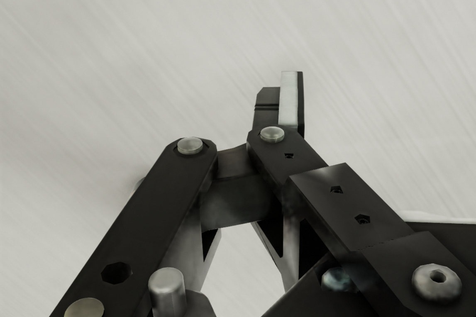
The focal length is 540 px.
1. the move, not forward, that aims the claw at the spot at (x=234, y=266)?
Left by 63 millimetres, down by 157 millimetres.
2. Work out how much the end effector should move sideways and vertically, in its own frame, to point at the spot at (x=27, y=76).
Left by 164 millimetres, down by 36 millimetres.
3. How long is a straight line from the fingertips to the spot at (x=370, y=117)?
About 99 millimetres.
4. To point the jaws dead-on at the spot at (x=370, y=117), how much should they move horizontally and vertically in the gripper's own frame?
Right by 8 millimetres, down by 53 millimetres.
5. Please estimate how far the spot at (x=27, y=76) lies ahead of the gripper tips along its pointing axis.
About 87 millimetres.
